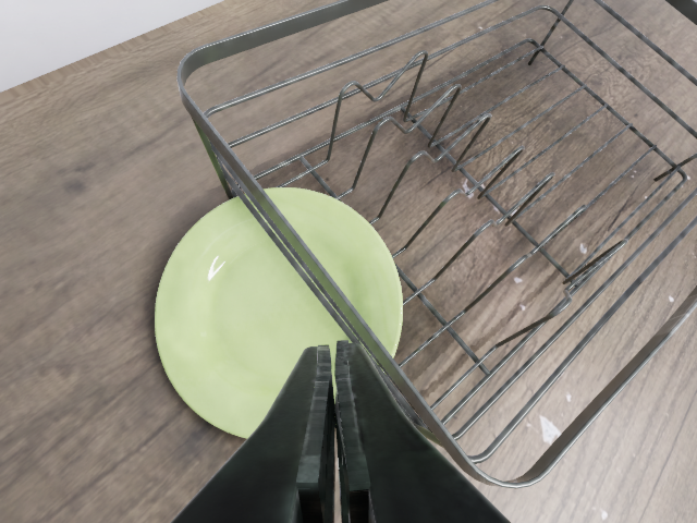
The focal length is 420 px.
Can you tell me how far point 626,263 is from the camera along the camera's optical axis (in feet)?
0.951

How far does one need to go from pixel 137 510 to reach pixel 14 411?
0.287 feet

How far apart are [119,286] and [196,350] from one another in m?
0.069

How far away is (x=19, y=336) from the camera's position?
24.4cm

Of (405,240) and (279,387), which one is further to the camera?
(405,240)

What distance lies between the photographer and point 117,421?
0.236m

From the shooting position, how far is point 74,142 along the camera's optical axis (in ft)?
0.995

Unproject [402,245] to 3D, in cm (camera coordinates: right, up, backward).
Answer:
(4.2, 1.2, -32.3)

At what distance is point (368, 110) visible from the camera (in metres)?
0.375

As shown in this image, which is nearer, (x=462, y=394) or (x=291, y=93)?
(x=462, y=394)

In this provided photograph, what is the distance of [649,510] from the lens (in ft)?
0.909

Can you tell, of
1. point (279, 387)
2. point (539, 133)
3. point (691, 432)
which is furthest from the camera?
point (539, 133)

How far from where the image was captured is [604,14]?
1.715 ft

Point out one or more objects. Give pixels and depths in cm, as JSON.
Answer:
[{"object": "grey wire dish rack", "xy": [297, 23], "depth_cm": 23.9}]

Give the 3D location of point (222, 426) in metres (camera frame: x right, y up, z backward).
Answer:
(-0.072, -0.094, -0.237)

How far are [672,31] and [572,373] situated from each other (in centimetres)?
51.5

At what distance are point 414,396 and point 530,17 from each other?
505 millimetres

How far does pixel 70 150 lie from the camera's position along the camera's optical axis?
0.300 metres
